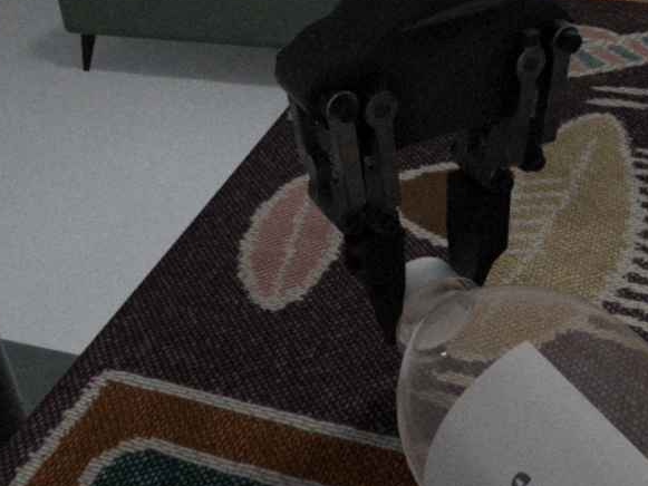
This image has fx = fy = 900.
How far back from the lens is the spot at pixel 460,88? approximately 278 millimeters
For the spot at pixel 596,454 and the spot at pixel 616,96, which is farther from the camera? the spot at pixel 616,96
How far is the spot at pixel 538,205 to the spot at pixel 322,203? approximately 203 millimeters
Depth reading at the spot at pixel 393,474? approximately 328 millimeters
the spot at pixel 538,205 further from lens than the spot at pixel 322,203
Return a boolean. true
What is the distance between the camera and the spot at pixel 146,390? approximately 371 millimeters
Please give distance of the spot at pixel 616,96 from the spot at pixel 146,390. approximately 337 millimeters
